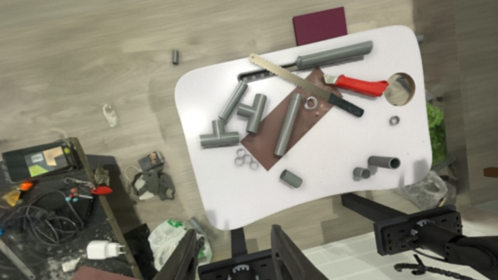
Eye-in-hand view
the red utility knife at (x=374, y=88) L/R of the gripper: Right
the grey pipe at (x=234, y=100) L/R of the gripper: Right
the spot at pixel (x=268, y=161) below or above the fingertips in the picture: Above
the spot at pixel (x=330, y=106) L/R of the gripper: Right
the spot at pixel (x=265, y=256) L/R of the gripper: Right
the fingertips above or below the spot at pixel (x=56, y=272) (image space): Above
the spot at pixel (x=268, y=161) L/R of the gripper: Right
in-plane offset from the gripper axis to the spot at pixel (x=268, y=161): Right: 93 millimetres, then down: 90 millimetres
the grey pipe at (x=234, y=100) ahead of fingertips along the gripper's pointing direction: 282 millimetres
